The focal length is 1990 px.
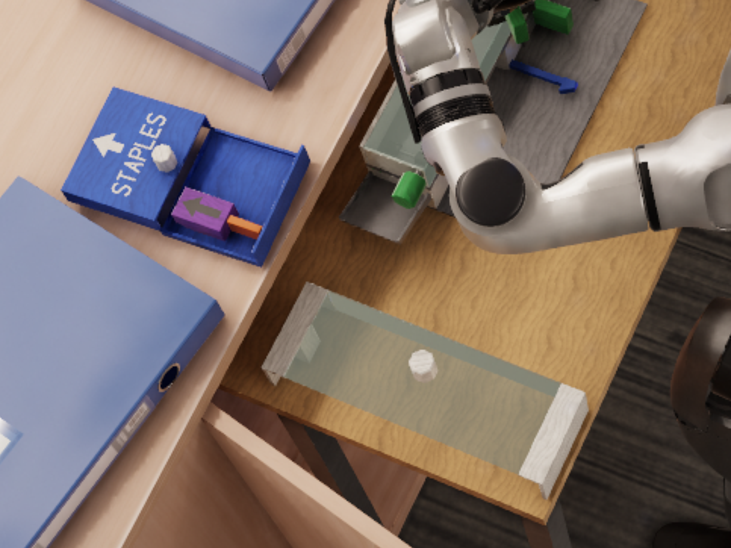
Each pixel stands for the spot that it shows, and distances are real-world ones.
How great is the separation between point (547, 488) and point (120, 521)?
371 mm

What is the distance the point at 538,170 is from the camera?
1883 millimetres

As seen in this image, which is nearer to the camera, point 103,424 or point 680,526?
point 103,424

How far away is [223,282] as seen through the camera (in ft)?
5.813

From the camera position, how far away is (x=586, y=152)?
188.7 centimetres

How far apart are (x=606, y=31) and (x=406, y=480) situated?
0.823 meters

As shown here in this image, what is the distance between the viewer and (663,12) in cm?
193.4

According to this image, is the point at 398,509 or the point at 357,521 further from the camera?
the point at 398,509

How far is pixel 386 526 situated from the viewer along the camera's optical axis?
253.6cm

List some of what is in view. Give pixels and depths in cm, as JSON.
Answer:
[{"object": "purple block", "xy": [211, 214], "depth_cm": 177.1}, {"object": "cover", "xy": [330, 338], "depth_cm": 180.3}, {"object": "cabinet door", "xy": [300, 501], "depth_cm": 177.2}]

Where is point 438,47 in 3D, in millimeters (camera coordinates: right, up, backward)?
(57, 176, -1545)

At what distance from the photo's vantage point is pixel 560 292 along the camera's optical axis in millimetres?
1833

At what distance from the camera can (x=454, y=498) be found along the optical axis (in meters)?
2.587

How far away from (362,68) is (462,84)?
1.026 feet

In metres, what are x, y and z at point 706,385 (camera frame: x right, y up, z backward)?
(0.327, -0.107, -1.903)

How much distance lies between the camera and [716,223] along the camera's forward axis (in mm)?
1528

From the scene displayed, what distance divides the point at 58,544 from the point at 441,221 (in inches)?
18.60

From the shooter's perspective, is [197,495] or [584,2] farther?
[584,2]
